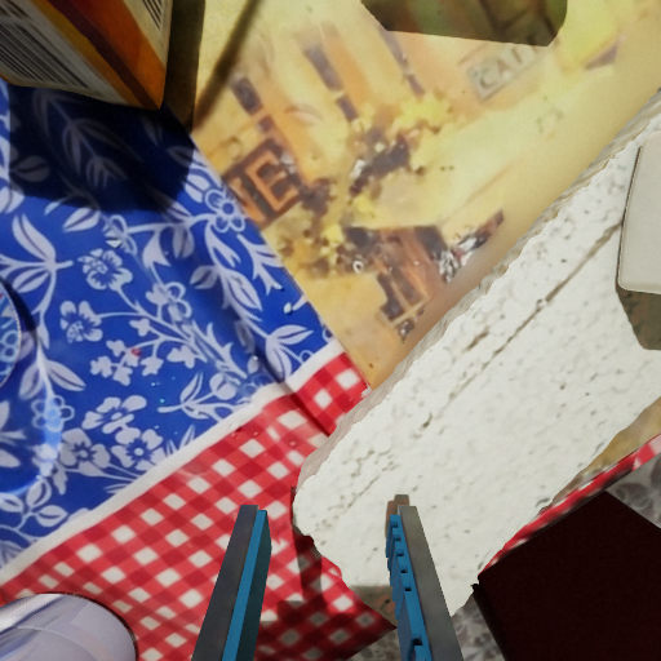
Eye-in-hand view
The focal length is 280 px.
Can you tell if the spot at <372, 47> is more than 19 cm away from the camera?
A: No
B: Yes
A
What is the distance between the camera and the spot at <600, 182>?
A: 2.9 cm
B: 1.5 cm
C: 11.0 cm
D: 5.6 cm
C
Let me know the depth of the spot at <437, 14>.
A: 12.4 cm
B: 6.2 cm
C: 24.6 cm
A
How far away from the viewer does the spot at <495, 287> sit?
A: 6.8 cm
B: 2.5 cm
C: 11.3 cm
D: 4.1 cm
C
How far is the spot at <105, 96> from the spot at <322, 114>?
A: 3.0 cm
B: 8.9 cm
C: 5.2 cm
B
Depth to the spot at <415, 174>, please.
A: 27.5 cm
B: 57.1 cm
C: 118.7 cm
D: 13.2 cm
D
